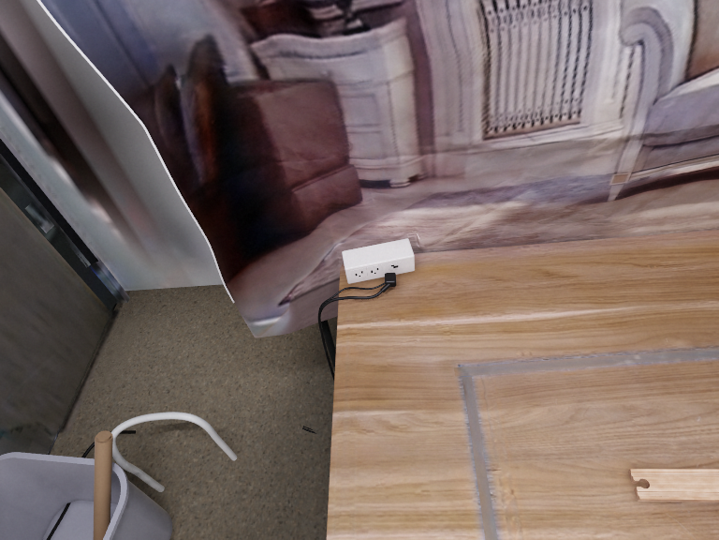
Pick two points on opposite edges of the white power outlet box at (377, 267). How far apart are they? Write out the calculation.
Physical size ≈ 13.5 cm
Endpoints: (346, 274), (414, 261)
Apparent size = √((414 - 346)² + (274 - 261)²) = 69 px
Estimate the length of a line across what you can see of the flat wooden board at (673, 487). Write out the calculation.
Physical size ≈ 4.2 cm
Endpoints: (673, 468), (673, 501)
Apparent size = 501 - 468 = 33 px
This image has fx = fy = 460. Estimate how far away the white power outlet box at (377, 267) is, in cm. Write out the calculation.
Depth = focal length × physical size / apparent size = 460 × 13.5 / 69 = 90.0 cm
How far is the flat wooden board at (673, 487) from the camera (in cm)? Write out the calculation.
Depth = focal length × physical size / apparent size = 460 × 4.2 / 33 = 58.5 cm
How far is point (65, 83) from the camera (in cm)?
142.4
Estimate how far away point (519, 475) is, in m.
0.65
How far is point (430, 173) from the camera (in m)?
0.76
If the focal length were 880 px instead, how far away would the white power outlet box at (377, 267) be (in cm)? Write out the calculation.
Depth = focal length × physical size / apparent size = 880 × 13.5 / 69 = 172.2 cm
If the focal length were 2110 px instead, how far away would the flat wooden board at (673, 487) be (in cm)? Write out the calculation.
Depth = focal length × physical size / apparent size = 2110 × 4.2 / 33 = 268.5 cm
